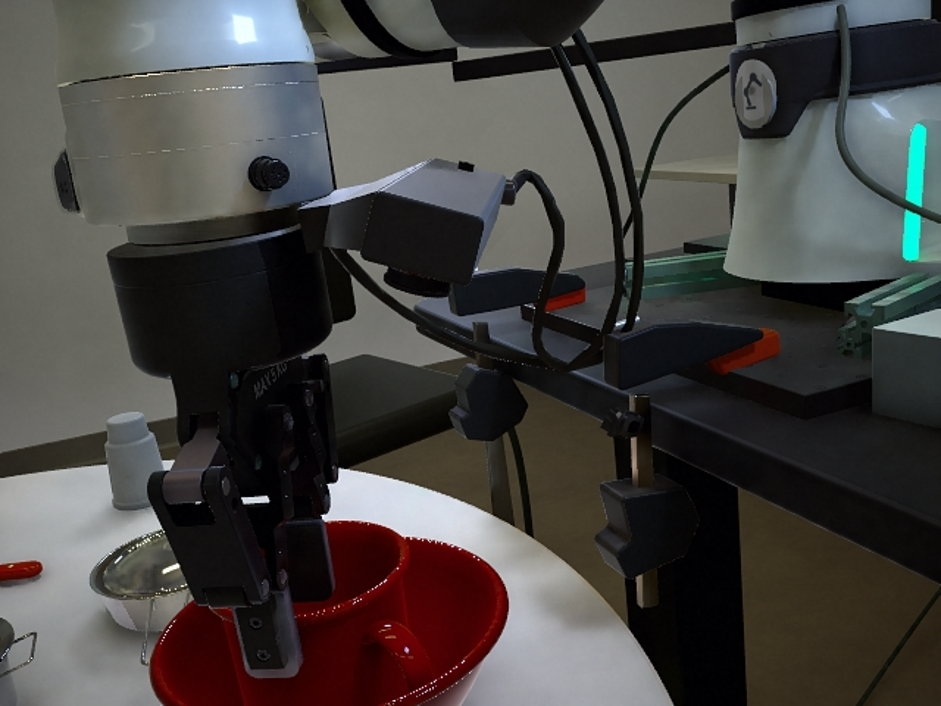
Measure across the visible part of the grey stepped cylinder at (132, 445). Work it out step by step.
Real size ≈ 7.7 cm
Edges: (128, 411), (141, 508)
Size in the image = √((141 - 128)² + (508 - 411)²) = 98 px
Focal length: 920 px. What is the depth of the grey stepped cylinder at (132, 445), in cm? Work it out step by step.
Distance from the camera = focal length × real size / size in the image = 920 × 7.7 / 98 = 72.3 cm
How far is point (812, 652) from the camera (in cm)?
161.3
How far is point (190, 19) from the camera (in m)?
0.282
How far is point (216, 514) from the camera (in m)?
0.295
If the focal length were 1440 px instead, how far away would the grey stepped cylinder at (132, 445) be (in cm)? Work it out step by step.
Distance from the camera = focal length × real size / size in the image = 1440 × 7.7 / 98 = 113.1 cm
